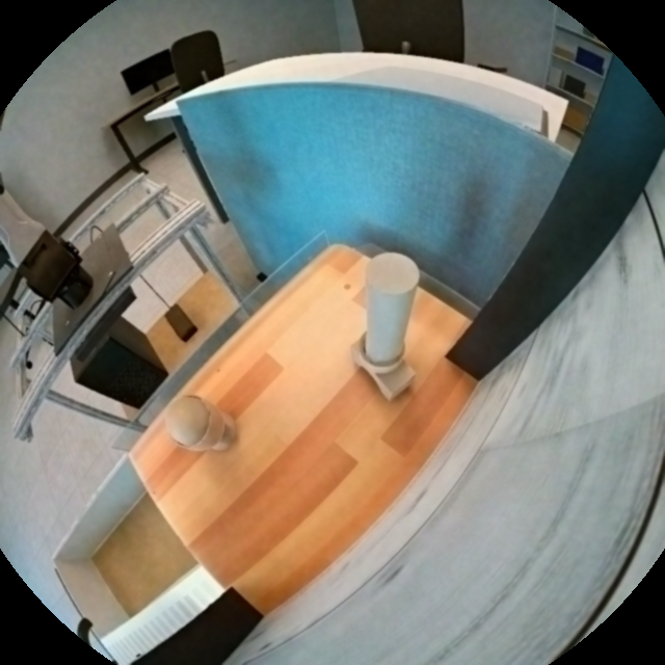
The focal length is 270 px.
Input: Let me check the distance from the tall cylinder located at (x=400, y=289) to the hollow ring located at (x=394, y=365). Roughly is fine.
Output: Just about 10 cm.
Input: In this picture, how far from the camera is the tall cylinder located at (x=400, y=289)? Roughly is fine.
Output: I'd say 13 cm.
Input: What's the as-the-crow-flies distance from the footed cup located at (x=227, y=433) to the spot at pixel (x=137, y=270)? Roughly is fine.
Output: About 28 cm, straight-line.
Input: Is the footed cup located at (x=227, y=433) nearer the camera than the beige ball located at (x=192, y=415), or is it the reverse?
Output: That's the beige ball.
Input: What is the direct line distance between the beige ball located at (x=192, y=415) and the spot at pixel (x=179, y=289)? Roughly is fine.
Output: I'd say 112 cm.
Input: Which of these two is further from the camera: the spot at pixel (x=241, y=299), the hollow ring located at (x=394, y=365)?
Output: I think the spot at pixel (x=241, y=299).
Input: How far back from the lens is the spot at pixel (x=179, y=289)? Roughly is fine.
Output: About 111 cm from the camera.
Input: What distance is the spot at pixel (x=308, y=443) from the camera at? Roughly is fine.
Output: 24 cm from the camera.
